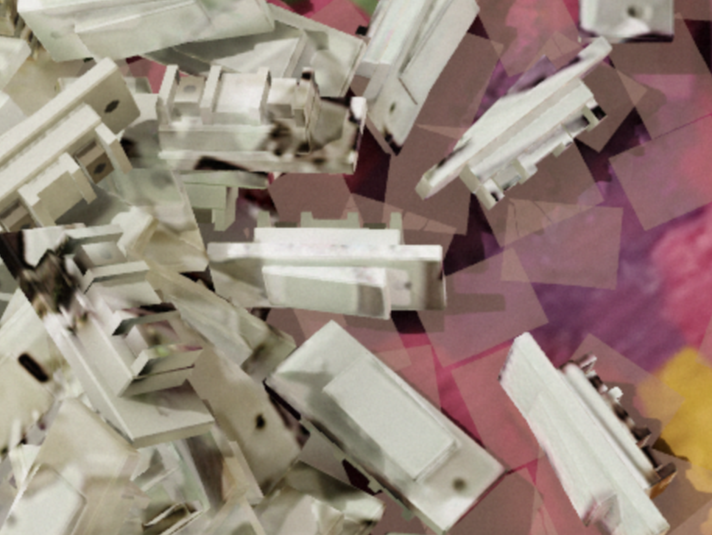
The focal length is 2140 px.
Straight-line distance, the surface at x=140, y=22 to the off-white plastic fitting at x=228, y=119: 0.032 m.
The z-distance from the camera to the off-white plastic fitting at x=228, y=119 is 0.487 m.
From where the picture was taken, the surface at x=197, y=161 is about 0.491 m away.
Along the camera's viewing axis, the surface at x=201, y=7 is 0.495 m out.
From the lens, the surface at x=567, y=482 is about 0.494 m away.
